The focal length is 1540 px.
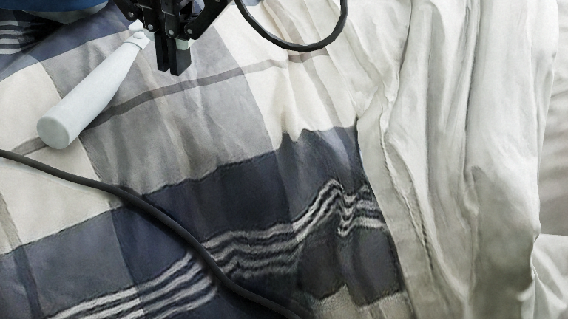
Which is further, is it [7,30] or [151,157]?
[7,30]

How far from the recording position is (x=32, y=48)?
1.327 m

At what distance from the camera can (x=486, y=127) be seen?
1.271 metres

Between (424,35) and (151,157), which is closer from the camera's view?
(151,157)

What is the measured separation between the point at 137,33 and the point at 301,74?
0.143 meters

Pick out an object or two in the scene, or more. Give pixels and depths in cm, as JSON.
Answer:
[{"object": "ironing board", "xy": [58, 133], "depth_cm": 120.6}]

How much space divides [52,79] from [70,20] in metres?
0.101

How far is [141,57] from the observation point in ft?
4.200

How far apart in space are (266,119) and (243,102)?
0.024 m

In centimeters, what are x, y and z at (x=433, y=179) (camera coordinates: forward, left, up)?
(126.6, -12.3, -1.7)

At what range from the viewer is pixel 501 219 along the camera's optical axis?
126.0cm

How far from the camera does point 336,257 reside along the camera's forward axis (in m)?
1.270

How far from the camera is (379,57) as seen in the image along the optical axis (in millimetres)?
1302

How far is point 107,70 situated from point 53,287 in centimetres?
19.2

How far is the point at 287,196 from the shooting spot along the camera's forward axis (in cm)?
125.3

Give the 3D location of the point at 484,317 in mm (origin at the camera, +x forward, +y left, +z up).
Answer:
(1311, -171, -135)

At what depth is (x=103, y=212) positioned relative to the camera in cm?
120.2
